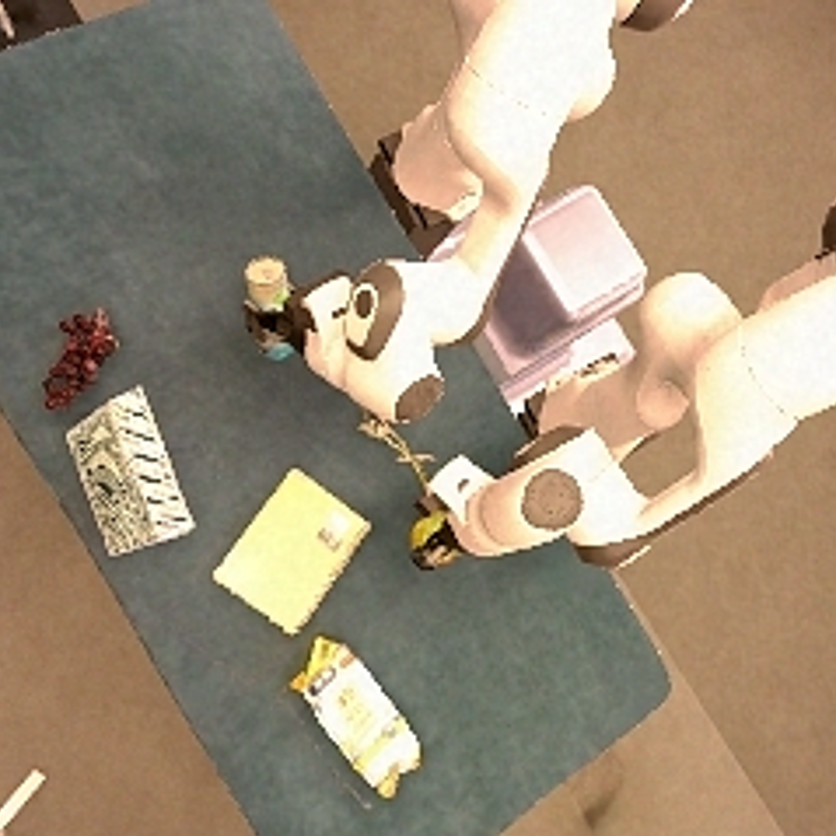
Give an estimate of the overall length of the yellow spiral notebook at column 285, row 571. Reply in plain English. Maybe 209 millimeters.
71 millimeters wide hole, the yellow spiral notebook at column 285, row 571 pass or not
True or false? False.
